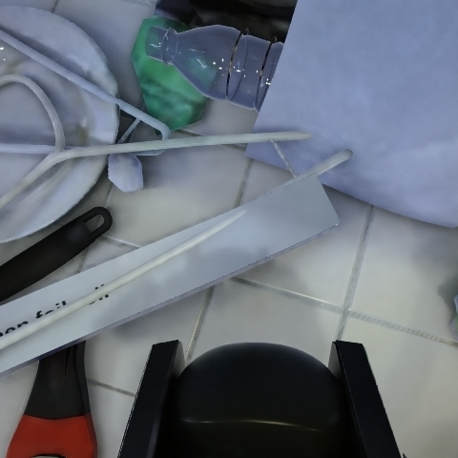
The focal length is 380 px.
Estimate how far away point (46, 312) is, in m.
0.250
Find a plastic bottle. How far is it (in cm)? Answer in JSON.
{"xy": [221, 68], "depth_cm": 29.3}
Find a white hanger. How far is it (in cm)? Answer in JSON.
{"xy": [29, 52], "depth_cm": 32.4}
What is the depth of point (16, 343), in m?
0.246
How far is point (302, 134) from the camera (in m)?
0.291
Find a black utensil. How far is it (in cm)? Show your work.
Position in the image: (42, 265)
Edge pixels: (20, 253), (37, 281)
Size in pixels = sqrt((37 - 20)^2 + (281 - 253)^2) = 33 px
Real size: about 2.7 cm
Distance = focal length * real size / size in pixels = 380 * 2.7 / 33 = 31.1 cm
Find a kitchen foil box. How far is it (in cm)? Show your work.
Position in the image: (277, 214)
Edge pixels: (121, 255), (146, 313)
Size in pixels = sqrt((146 - 121)^2 + (313 - 255)^2) = 63 px
Real size: about 4.6 cm
Distance = focal length * real size / size in pixels = 380 * 4.6 / 63 = 27.7 cm
